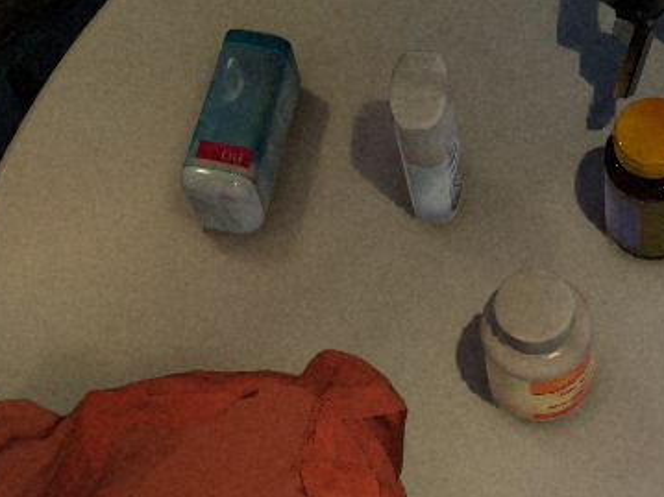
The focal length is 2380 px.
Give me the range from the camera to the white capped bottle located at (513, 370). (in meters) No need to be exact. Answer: 1.2 m
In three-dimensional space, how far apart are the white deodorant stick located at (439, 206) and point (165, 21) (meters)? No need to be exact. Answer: 0.2 m
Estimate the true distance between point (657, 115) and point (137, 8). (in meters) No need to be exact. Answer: 0.3 m
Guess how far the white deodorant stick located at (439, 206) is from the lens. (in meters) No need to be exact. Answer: 1.3 m
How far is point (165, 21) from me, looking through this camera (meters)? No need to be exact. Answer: 1.4 m
